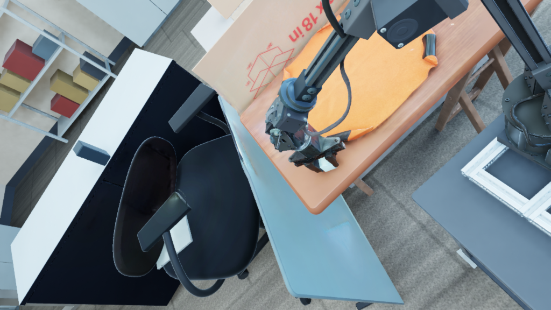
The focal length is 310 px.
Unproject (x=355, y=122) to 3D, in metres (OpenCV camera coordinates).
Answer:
(0.151, -0.061, 0.578)

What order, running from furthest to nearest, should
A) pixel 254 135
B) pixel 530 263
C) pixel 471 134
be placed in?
pixel 471 134, pixel 254 135, pixel 530 263

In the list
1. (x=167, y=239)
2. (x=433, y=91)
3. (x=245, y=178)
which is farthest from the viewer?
(x=245, y=178)

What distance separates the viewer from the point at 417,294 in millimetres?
1074

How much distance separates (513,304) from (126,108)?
153.5cm

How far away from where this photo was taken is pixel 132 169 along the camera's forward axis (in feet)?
3.427

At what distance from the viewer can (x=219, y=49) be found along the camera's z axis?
0.679 metres

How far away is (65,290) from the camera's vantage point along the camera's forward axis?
1.269 m

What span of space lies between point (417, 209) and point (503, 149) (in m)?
0.773

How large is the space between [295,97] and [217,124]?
794mm

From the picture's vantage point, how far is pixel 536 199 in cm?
41.8

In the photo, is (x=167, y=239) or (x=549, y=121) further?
(x=167, y=239)

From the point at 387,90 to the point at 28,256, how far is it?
1533mm

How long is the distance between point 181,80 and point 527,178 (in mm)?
1184

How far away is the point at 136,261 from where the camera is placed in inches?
37.91

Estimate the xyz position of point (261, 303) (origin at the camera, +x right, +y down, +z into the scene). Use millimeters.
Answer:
(-65, 675, 1402)

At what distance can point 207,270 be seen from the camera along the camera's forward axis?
0.932 m

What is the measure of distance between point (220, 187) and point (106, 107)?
79.0 centimetres

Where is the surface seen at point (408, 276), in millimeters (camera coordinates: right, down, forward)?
(480, 440, 1110)

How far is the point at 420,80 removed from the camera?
1.771 feet

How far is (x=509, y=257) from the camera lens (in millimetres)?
429

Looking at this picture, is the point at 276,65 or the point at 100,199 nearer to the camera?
the point at 276,65

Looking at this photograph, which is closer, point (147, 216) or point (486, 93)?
point (147, 216)
